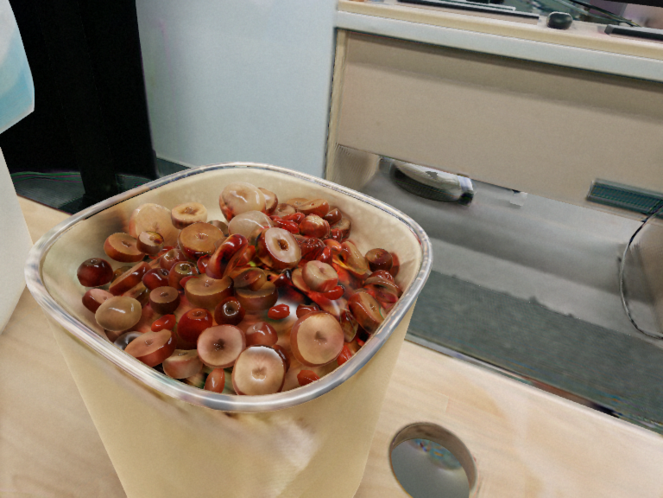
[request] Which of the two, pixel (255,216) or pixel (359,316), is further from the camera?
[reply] pixel (255,216)
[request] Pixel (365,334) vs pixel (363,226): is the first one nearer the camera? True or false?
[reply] true
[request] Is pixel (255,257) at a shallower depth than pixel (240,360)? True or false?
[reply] false
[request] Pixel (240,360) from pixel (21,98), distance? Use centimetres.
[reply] 21.1 cm
